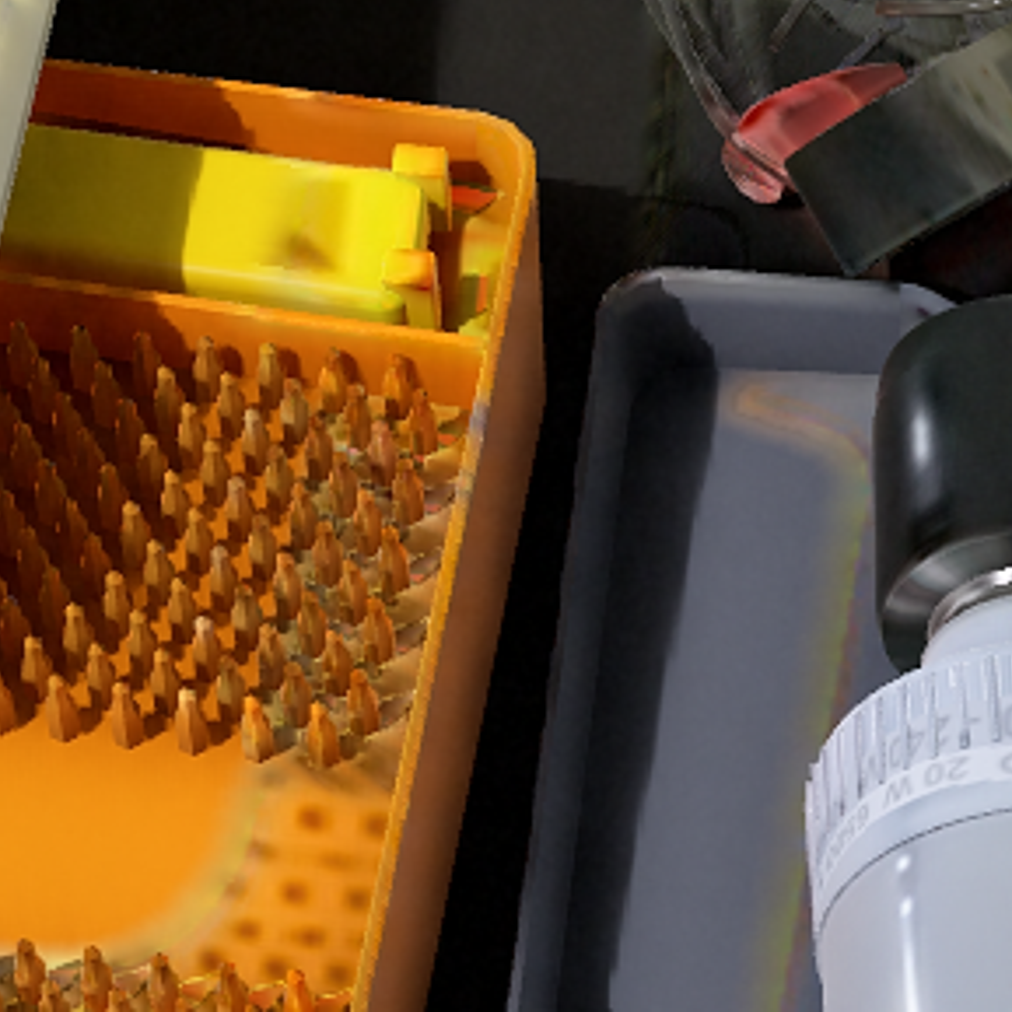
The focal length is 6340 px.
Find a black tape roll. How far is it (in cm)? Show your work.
Pixel: (887, 155)
Edge pixels: (921, 70), (994, 198)
Size in pixels = √((994 - 921)² + (198 - 70)²) = 147 px
True size ≈ 1.9 cm
Depth = focal length × true size / size in pixels = 6340 × 1.9 / 147 = 81.9 cm
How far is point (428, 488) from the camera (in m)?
0.809
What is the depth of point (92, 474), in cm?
81.2
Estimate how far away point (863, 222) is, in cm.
83.4
